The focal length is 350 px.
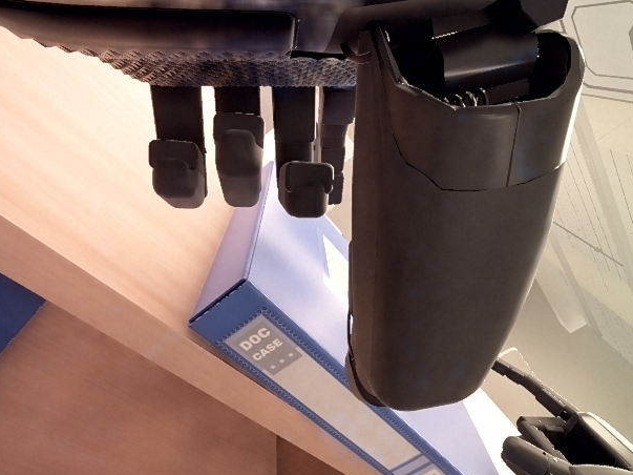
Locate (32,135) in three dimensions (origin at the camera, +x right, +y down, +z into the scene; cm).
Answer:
(-12.5, -4.5, 15.5)

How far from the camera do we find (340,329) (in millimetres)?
205

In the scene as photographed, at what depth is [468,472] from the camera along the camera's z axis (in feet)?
0.788

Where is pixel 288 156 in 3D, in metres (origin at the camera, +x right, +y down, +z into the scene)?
(-0.011, -0.031, 0.133)

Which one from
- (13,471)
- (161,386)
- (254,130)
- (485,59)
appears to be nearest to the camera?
(485,59)

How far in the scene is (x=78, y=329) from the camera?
0.571 meters

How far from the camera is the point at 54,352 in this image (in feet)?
1.704

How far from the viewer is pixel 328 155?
0.180m

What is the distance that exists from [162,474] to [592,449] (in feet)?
1.856

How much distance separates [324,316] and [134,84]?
24.3 cm

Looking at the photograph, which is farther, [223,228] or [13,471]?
[13,471]

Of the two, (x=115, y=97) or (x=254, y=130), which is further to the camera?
(x=115, y=97)

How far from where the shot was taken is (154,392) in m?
0.613

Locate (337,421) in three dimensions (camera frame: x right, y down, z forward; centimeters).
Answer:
(1.2, 10.3, 19.3)

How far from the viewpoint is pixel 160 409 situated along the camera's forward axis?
1.972 ft

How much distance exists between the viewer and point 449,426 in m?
0.271

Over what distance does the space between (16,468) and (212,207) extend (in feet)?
1.381

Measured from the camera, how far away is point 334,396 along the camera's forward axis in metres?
0.184

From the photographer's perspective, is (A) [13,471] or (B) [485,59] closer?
(B) [485,59]

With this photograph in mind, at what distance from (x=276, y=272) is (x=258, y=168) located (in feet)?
0.307

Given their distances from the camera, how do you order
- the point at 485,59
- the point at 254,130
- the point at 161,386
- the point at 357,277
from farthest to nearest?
the point at 161,386, the point at 254,130, the point at 357,277, the point at 485,59

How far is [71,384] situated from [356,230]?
61.3cm
